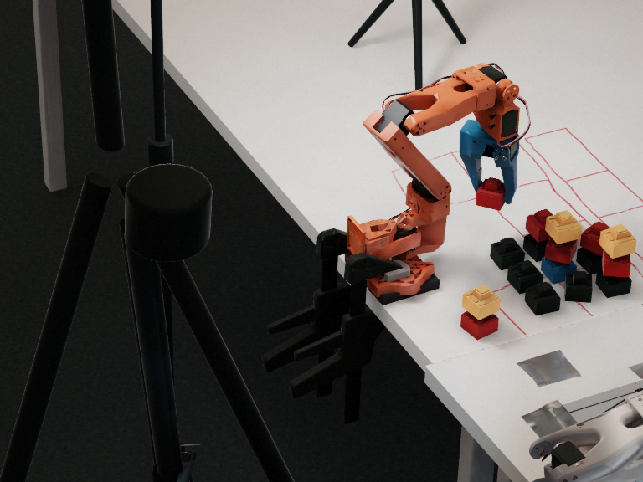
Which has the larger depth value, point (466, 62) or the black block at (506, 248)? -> Point (466, 62).
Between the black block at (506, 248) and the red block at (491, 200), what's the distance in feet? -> 0.2 feet.
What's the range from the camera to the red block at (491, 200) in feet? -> 8.7 feet.
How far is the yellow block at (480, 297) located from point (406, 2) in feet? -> 2.6 feet.
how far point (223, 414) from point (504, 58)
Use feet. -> 2.8 feet.
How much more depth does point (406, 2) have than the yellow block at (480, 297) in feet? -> 2.2 feet.
